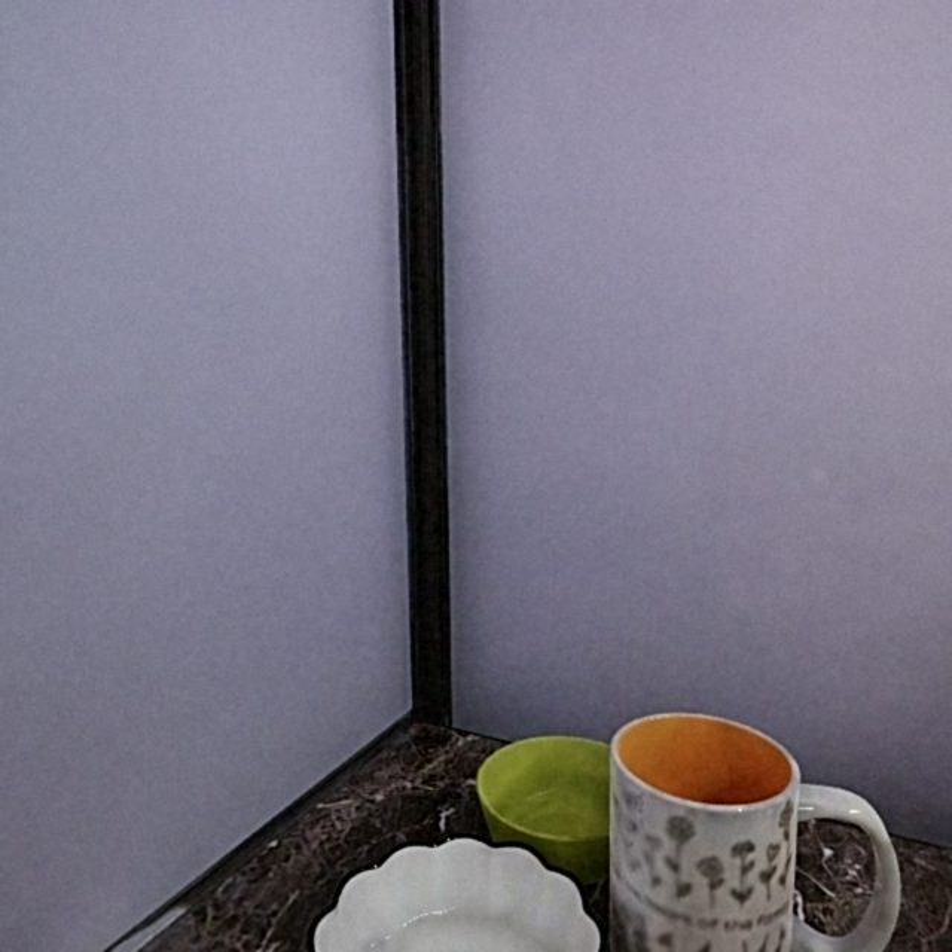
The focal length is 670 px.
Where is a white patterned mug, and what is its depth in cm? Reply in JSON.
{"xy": [726, 809], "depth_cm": 29.0}
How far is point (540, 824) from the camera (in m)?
0.46
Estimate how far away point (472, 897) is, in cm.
38.1
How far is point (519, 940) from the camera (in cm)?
36.1
